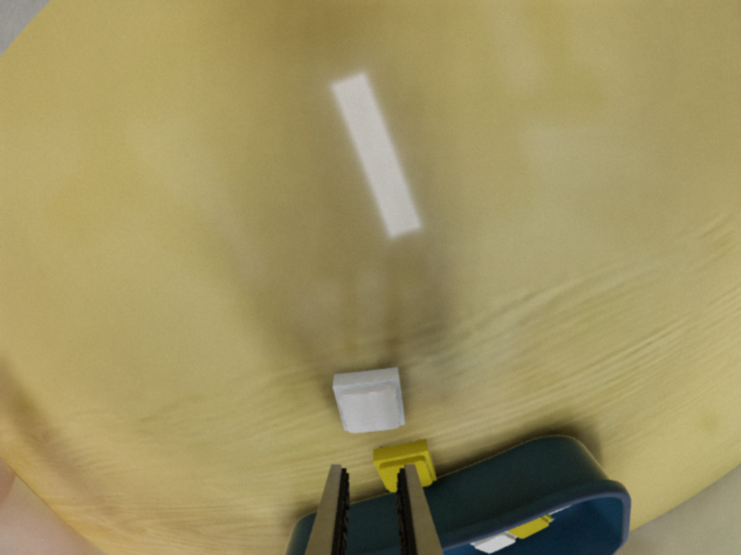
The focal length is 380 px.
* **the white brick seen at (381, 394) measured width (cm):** 3.1
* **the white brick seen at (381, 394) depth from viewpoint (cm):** 16.6
